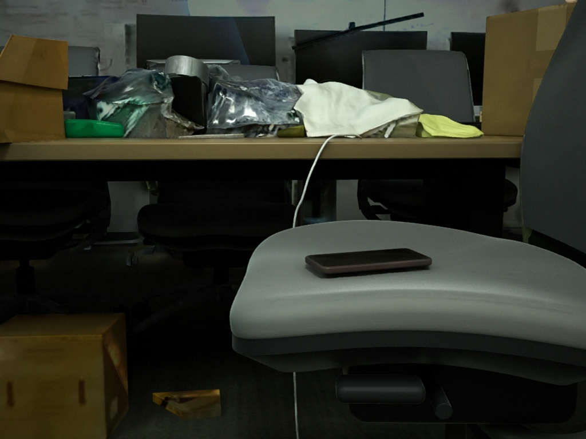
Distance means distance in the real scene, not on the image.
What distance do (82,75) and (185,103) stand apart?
3.809 feet

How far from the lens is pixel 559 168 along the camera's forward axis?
944mm

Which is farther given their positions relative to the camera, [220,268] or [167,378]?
[220,268]

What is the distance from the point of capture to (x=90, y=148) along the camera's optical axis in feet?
3.599

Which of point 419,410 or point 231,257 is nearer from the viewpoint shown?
point 419,410

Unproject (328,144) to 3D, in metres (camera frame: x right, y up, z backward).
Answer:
(0.061, 0.128, -1.130)

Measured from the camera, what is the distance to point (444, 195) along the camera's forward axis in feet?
5.814

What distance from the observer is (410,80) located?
2.621m

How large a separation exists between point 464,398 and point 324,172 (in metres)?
0.984

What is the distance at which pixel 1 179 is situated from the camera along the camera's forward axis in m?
1.645

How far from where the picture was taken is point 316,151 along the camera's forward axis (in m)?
1.130

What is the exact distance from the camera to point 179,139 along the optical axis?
4.000 ft

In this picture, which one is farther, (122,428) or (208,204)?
(208,204)

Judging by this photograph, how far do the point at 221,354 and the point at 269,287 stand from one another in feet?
4.534

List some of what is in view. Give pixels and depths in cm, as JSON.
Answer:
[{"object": "clear plastic bag", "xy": [229, 107], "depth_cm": 130.8}, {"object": "yellow cloth", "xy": [434, 127], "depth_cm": 133.9}, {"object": "phone", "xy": [367, 261], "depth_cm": 82.5}]

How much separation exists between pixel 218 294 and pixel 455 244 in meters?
1.361

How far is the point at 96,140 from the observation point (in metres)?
1.160

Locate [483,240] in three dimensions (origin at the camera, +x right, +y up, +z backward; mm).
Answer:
(296, -33, -1036)
